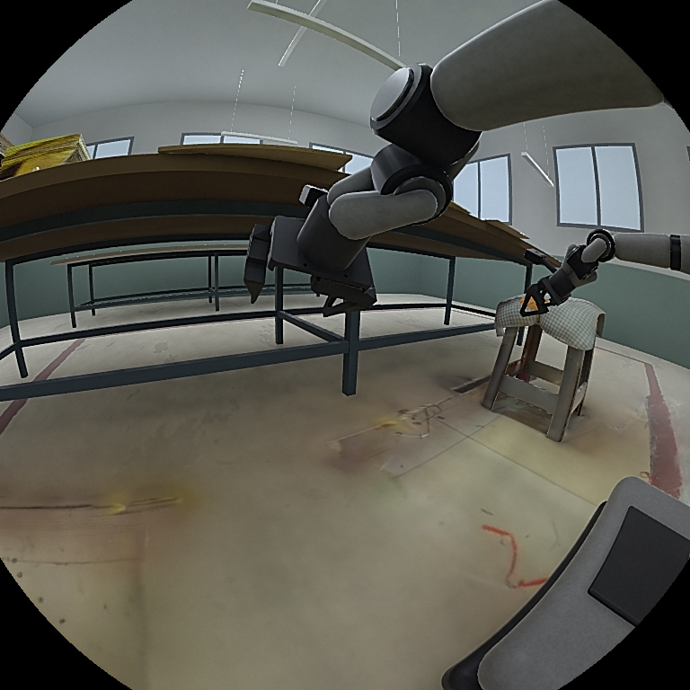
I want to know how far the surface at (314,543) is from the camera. 0.441 metres
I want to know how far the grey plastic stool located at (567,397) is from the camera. 0.707 metres
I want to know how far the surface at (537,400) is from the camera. 0.806 metres
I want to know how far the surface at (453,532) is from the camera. 0.459 metres
